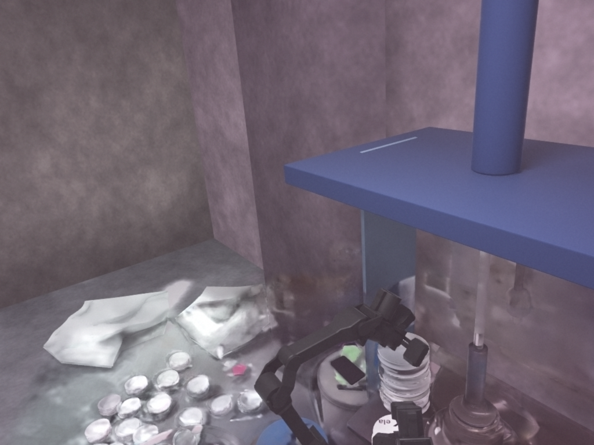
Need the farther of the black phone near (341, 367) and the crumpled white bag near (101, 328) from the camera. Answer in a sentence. Comparing the crumpled white bag near (101, 328) and the black phone near (341, 367), the more distant object is the crumpled white bag.
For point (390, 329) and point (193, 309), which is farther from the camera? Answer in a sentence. Between point (390, 329) and point (193, 309), the greater distance from the camera belongs to point (193, 309).
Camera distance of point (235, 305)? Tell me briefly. The range from the camera to point (235, 305) is 2.71 m.
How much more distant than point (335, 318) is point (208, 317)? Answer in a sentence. Taking point (335, 318) as the reference, point (208, 317) is farther away by 1.55 m.
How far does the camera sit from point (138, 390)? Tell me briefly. The scene depth at point (138, 390) is 2.41 m.
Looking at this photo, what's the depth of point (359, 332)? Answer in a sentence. The estimated depth of point (359, 332) from the camera is 1.07 m.
